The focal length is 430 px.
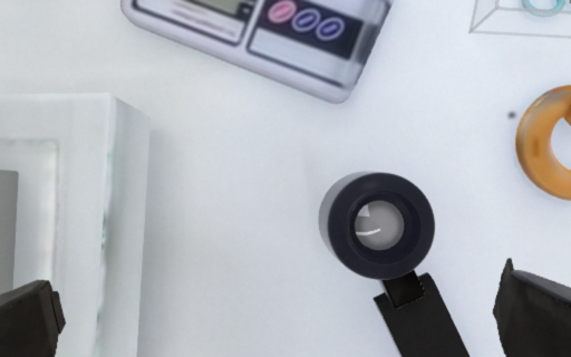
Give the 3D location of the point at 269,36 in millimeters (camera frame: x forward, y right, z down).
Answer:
(231, -9, -77)

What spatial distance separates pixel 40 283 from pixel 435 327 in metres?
0.189

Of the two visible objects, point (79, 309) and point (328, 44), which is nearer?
point (79, 309)

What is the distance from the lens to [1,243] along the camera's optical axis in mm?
164

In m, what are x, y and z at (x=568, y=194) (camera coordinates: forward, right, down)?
(0.225, 0.149, 0.009)

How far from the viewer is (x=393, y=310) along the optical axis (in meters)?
0.215

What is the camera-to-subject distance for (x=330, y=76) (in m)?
0.230

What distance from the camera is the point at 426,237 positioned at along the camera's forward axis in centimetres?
19.0

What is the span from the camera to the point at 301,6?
23.2 cm

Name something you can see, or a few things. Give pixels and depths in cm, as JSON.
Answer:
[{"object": "orange ring", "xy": [540, 117], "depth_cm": 22.5}, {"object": "clear tool organizer", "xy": [493, 21], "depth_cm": 22.4}]

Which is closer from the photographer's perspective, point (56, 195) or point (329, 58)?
point (56, 195)

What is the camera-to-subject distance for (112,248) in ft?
0.599

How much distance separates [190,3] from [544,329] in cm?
22.1

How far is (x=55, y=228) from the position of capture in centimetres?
17.3

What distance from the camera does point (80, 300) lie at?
0.563 feet

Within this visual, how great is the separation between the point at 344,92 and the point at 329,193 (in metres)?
0.056

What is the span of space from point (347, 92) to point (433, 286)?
0.110 meters
